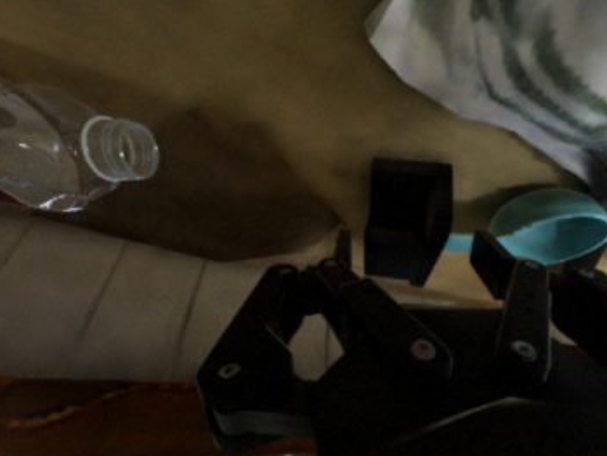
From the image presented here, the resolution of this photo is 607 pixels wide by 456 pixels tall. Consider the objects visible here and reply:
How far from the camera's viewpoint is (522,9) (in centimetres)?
8.1

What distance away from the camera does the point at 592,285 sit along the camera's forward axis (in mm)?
85

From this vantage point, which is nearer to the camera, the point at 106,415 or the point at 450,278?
the point at 106,415

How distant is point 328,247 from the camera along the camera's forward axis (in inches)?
10.55

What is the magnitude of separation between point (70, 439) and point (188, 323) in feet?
0.667

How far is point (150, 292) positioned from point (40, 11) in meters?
0.267

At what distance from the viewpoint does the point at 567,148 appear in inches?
4.69

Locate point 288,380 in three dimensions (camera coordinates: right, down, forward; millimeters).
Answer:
(-2, 40, 75)

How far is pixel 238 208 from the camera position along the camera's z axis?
0.226m

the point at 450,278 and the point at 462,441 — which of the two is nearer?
the point at 462,441

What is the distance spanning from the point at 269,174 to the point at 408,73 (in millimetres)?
104

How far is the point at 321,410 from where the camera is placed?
6.4 cm

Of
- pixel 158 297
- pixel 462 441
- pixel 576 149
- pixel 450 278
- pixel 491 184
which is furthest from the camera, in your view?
pixel 158 297

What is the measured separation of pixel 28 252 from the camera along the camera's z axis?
1.081ft

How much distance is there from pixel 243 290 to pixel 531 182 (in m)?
0.317

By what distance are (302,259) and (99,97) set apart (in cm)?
19.6

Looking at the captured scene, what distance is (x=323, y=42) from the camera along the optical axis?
11.6 centimetres

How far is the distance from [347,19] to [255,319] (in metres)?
0.113

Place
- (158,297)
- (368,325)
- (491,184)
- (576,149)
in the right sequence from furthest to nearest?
(158,297), (491,184), (576,149), (368,325)

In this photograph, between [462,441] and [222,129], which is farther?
[222,129]

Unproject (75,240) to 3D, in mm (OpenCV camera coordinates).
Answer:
(-228, 15, 345)

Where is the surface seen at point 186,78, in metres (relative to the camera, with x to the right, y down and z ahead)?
(-0.049, -0.067, 0.142)

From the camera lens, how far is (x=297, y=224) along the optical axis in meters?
0.235
